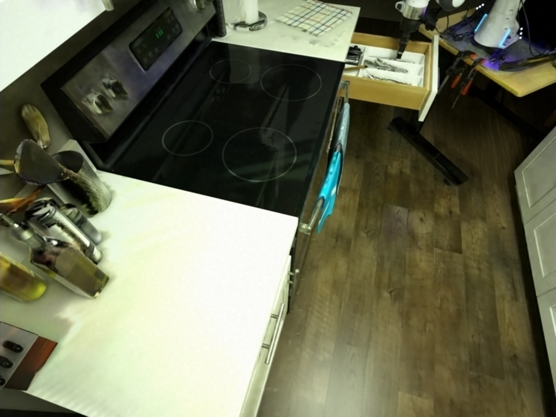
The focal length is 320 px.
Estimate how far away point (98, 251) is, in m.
0.754
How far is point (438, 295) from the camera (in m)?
1.646
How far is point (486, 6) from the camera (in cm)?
170.2
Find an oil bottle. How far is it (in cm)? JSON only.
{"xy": [78, 272], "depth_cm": 63.2}
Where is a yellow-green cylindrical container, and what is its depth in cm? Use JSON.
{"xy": [27, 289], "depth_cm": 67.5}
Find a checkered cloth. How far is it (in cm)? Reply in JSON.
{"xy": [322, 21], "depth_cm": 143.1}
